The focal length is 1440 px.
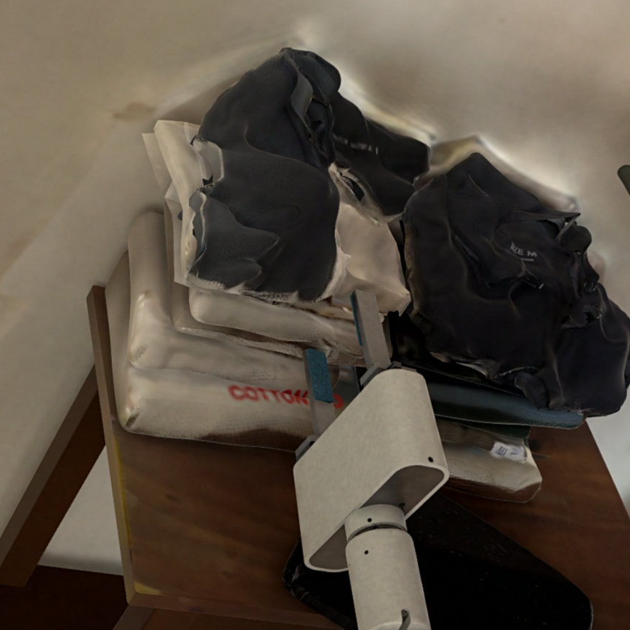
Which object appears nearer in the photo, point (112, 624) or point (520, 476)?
point (520, 476)

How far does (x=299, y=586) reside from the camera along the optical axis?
1.229 metres

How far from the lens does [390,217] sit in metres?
1.283

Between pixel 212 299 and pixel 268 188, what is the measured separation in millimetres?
109

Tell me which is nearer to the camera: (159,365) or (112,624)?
(159,365)

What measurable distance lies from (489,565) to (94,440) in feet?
1.419

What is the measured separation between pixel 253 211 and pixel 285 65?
0.132 metres

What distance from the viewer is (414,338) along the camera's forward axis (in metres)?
1.378

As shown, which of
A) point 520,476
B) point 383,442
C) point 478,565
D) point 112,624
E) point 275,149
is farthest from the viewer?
point 112,624

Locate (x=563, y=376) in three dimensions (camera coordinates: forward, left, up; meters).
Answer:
(1.392, -0.241, -0.059)

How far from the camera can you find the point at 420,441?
1055 mm

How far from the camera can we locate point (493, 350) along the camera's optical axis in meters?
1.355

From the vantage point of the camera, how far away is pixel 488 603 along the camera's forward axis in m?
1.314

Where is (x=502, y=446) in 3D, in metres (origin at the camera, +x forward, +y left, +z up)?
(1.454, -0.190, -0.133)

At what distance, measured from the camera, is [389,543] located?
1.057 metres

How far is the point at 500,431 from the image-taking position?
1.449 metres

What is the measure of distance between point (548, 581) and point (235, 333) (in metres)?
0.393
